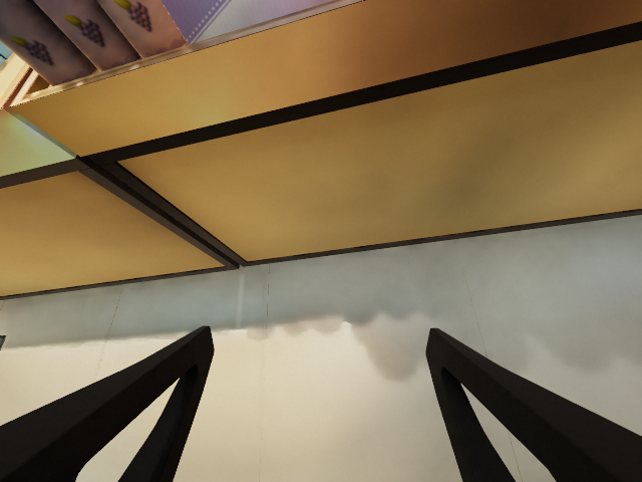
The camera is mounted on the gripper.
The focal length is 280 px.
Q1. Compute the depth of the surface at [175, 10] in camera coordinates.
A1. approx. 0.306 meters

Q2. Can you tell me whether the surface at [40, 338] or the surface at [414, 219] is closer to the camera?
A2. the surface at [414, 219]

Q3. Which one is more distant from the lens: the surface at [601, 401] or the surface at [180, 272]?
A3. the surface at [180, 272]

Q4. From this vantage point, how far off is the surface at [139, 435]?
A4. approx. 0.807 meters

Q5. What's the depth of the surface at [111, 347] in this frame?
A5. approx. 0.953 meters

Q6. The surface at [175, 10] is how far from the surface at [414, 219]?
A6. approx. 0.623 meters

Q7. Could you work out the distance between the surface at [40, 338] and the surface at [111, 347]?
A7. approx. 0.346 meters

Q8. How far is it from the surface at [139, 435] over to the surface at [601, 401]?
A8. approx. 1.184 meters

